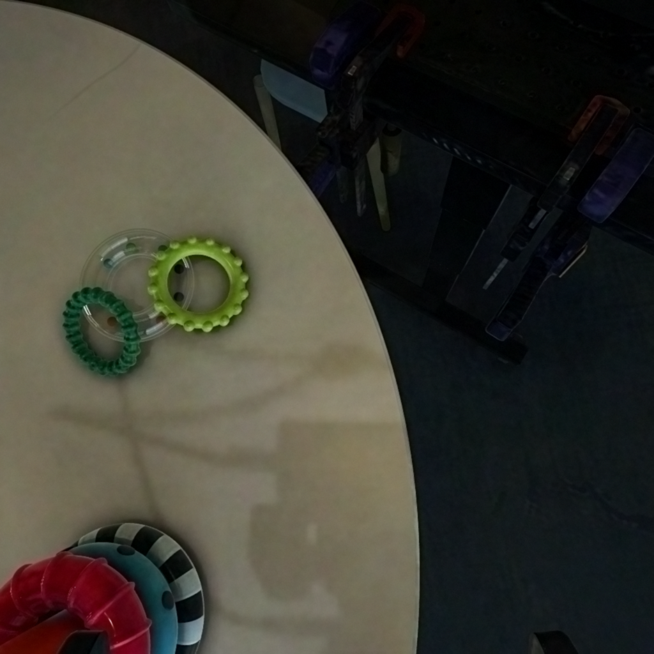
The left/right displacement of the dark green ring @ x=124, y=317 relative to the tool tip is 13.1 cm to the left.
Distance from the claw tips to pixel x=192, y=229 is estimated at 30.4 cm.
The dark green ring @ x=124, y=317 lies ahead of the gripper tips, along the gripper axis, by 21.6 cm.
For the TCP to aim directly at pixel x=202, y=630, the required in-plane correction is 7.6 cm to the left and 15.8 cm down.
To center on pixel x=273, y=570, the arm must translate left.
